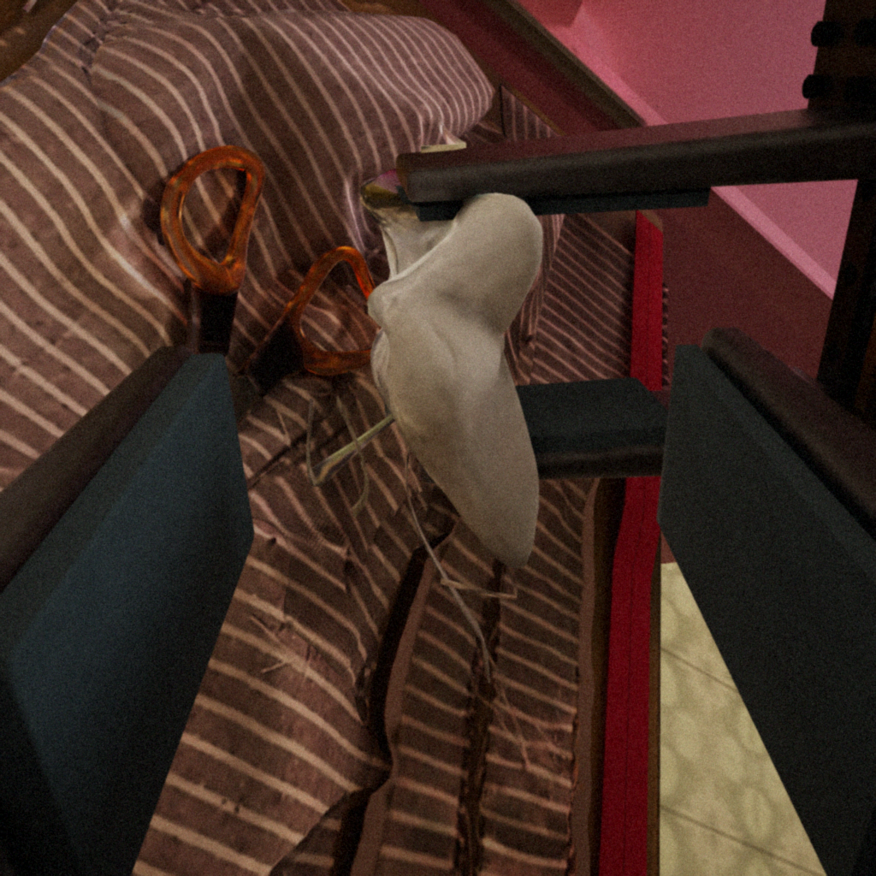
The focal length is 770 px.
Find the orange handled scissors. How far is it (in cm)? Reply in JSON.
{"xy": [204, 328], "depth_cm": 23.5}
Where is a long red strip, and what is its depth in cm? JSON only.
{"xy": [621, 758], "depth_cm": 30.6}
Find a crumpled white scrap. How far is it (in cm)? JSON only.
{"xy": [440, 375], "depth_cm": 8.3}
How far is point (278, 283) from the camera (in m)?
0.281
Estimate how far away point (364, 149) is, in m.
0.297
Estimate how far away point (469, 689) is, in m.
0.270
